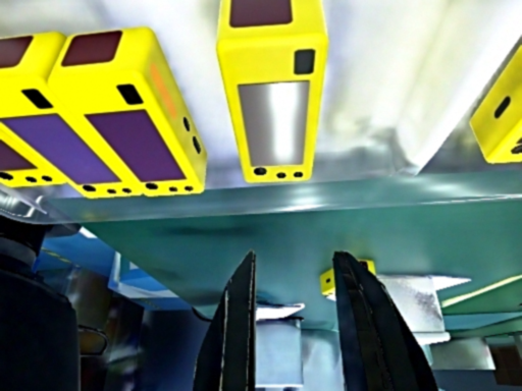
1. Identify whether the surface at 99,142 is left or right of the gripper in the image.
left
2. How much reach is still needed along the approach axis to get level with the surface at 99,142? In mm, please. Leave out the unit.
10
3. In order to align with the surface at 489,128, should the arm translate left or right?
right
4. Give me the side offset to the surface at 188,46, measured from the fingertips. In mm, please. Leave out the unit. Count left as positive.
+35
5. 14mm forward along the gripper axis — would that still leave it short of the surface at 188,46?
yes
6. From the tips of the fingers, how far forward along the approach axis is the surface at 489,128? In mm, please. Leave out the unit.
21
